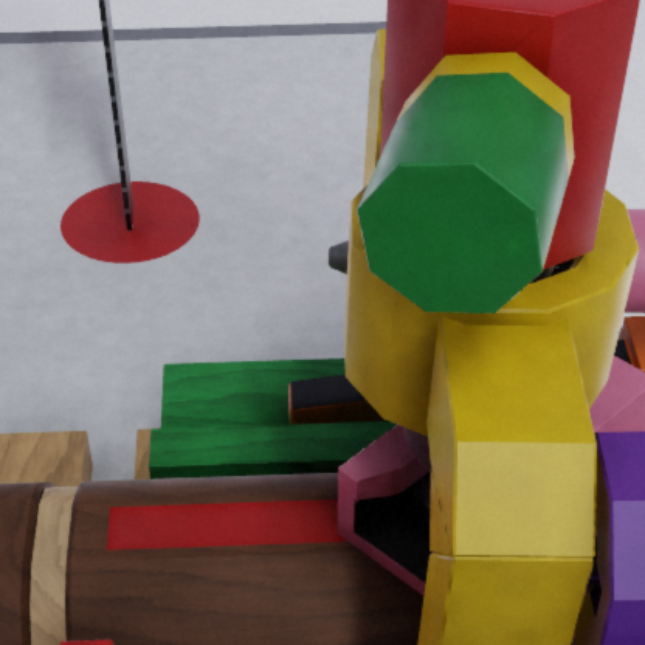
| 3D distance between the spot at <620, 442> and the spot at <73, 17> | 48.6 centimeters |
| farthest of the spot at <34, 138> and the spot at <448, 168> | The spot at <34, 138> |
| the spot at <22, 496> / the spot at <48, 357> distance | 11.4 centimeters |
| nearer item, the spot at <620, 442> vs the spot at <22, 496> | The spot at <620, 442> |
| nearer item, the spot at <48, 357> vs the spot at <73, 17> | The spot at <48, 357> |
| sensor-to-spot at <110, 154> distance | 36.5 centimeters |
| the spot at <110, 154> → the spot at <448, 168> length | 25.7 centimeters |
